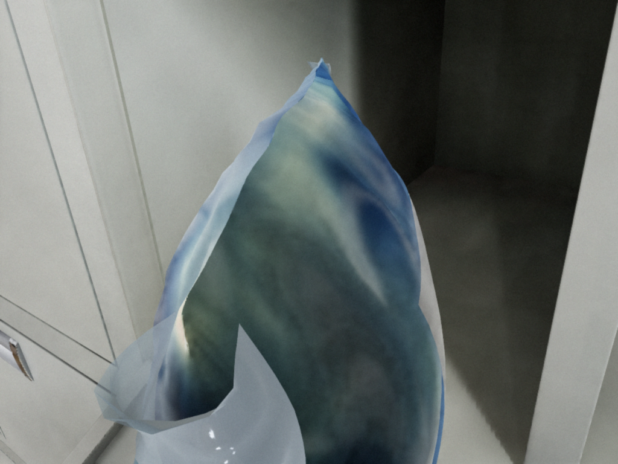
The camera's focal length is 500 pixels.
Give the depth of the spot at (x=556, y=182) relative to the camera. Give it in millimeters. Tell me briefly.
Roughly 513 mm.
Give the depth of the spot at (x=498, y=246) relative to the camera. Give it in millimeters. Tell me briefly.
Roughly 412 mm.
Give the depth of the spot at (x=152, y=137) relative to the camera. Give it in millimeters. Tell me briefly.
Roughly 251 mm.
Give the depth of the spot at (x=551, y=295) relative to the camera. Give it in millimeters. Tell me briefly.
Roughly 350 mm.
